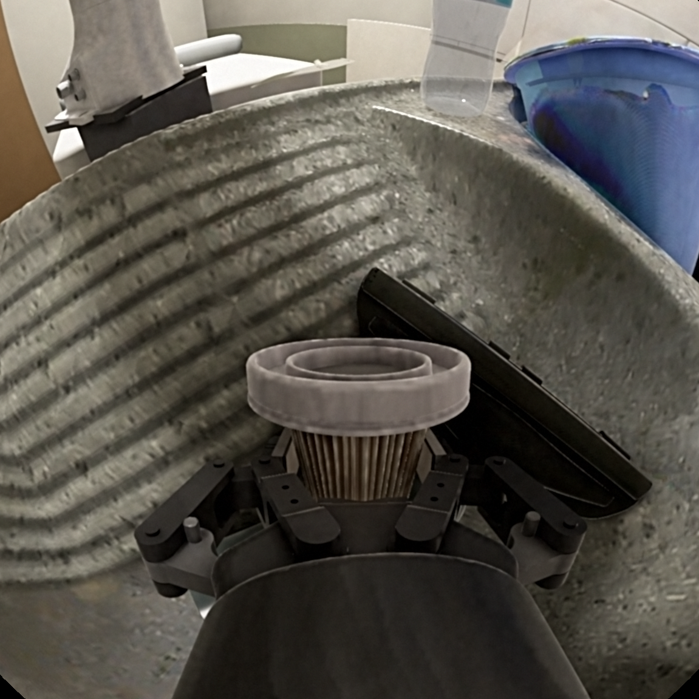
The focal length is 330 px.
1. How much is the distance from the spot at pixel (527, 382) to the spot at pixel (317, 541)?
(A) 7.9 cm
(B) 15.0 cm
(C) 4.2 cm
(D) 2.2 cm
(B) 15.0 cm
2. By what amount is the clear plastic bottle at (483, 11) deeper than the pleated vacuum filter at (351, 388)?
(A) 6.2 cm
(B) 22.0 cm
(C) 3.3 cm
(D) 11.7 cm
(C) 3.3 cm
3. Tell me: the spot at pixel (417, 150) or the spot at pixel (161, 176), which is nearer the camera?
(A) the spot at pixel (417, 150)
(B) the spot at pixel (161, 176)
(B) the spot at pixel (161, 176)
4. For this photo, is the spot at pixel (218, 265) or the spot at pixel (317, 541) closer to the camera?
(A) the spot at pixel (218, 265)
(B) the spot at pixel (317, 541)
(B) the spot at pixel (317, 541)
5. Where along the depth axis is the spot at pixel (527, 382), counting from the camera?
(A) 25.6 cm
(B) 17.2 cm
(B) 17.2 cm
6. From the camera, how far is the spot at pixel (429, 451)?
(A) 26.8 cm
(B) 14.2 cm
(B) 14.2 cm
